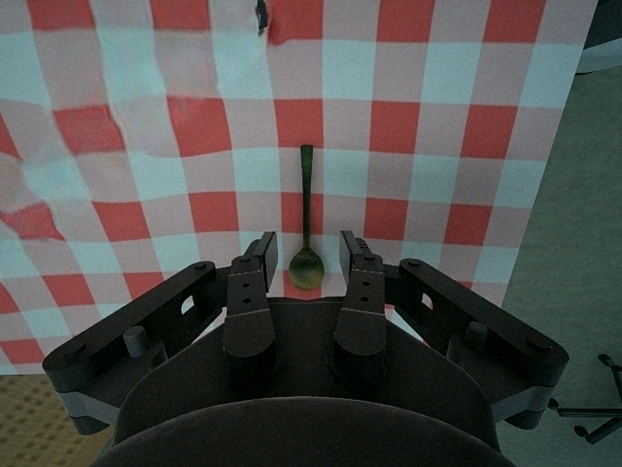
**Is the spoon at [309, 266] less than 100mm away from where the picture was taken? True or false?**
False

**nearer the camera? the point at [237, 299] or the point at [80, 13]**
The point at [237, 299]

**Can you tell how much farther the camera is from the point at [267, 144] than from the point at [387, 329]? I need it in mm.**
Around 134mm

**Say the depth of the point at [452, 201]. I need it in mm.**
Around 223mm

**How far does the camera sit from the point at [492, 293]? I need it in mm.**
Around 261mm

**distance from camera to the point at [109, 4]? I need it in mm.**
Around 171mm

**Distance from the point at [492, 293] to the spoon at [309, 266]? I need it in mm.**
Around 198mm

